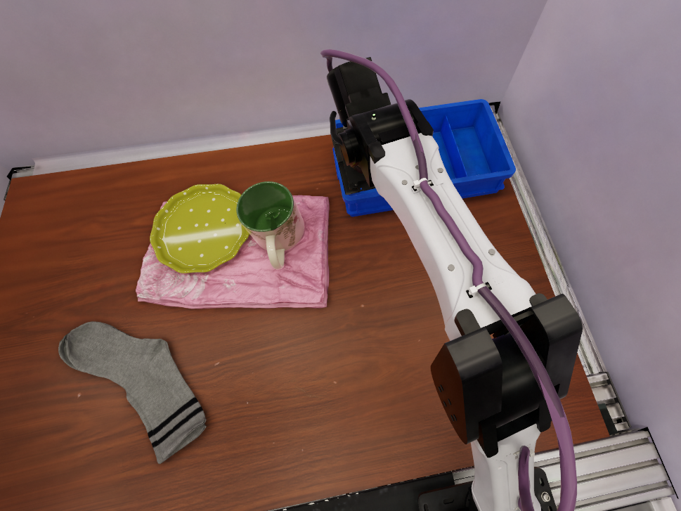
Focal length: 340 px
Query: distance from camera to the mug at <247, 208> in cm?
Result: 67.7 centimeters from the camera.
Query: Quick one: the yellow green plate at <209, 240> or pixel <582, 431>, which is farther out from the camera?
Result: The yellow green plate at <209, 240>, I'd say.
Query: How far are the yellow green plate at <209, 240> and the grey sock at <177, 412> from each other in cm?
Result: Roughly 31.0 centimeters in a straight line.
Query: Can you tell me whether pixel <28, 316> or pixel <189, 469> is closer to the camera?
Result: Pixel <189, 469> is closer to the camera.
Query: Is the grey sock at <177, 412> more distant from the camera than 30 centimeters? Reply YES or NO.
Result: YES
